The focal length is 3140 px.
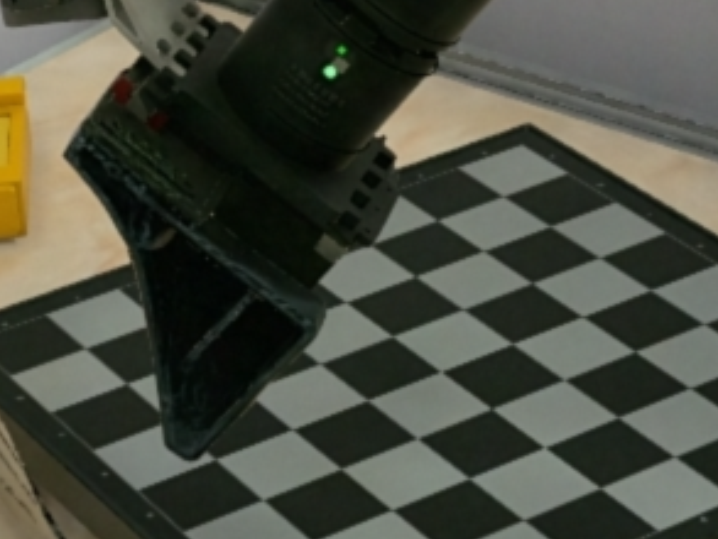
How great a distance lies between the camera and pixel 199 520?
3.955ft

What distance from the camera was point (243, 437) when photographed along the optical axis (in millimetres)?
1255

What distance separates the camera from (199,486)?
4.023ft

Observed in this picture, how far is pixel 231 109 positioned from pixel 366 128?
46mm

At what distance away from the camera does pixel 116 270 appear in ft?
4.52

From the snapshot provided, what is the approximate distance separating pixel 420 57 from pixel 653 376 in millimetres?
285

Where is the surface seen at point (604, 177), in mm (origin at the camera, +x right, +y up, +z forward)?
(111, 42, 1431)

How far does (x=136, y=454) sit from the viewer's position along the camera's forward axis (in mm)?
1248

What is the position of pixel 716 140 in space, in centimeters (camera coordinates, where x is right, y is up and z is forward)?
(17.4, 6.3, 153.6)

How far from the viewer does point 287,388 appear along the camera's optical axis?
4.220 feet

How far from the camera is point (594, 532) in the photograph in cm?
118.5

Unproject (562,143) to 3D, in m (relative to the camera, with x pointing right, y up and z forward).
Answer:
(0.094, 0.059, 1.459)

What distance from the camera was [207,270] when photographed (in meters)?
1.04

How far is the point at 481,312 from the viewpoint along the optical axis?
133.1cm

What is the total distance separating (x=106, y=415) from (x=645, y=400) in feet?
0.71
